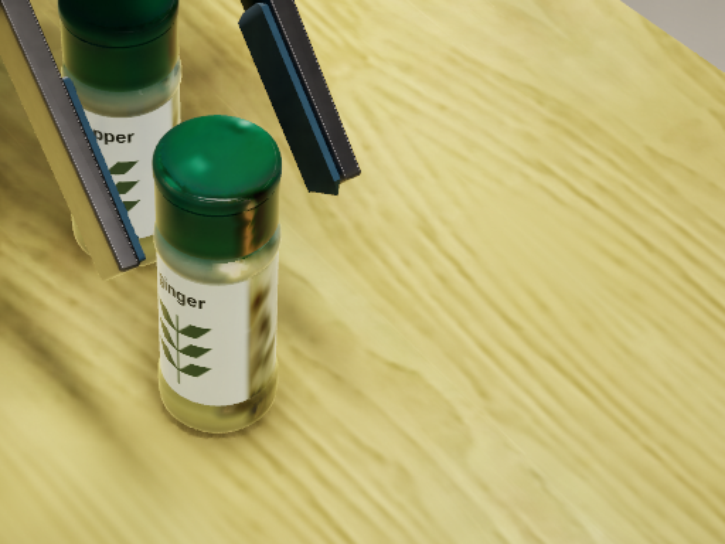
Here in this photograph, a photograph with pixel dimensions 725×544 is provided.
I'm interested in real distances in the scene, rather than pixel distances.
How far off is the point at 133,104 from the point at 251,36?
49 mm

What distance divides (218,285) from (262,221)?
0.024m

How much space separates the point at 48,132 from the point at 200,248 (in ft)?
0.169

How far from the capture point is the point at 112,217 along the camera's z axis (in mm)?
610

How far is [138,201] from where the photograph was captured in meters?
0.706

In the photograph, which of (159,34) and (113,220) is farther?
(159,34)

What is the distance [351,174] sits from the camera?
637mm

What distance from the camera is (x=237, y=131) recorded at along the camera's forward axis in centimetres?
63.0

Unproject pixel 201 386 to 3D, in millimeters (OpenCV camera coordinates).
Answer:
(-47, 33, 668)

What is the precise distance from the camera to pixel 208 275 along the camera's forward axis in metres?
0.632

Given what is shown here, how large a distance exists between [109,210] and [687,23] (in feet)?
4.577

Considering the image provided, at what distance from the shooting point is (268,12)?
634 mm

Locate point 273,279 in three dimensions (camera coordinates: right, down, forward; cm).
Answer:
(-2.5, 0.2, 65.1)

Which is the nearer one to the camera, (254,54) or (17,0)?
(17,0)

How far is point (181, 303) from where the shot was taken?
64.5cm

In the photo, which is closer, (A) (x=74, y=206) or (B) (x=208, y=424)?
(A) (x=74, y=206)

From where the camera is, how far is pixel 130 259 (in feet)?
2.002

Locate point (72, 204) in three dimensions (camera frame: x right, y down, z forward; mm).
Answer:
(-78, -18, 621)

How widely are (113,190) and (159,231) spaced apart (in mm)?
30

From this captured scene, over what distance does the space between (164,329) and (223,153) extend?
0.065 m

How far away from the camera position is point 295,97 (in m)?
0.636
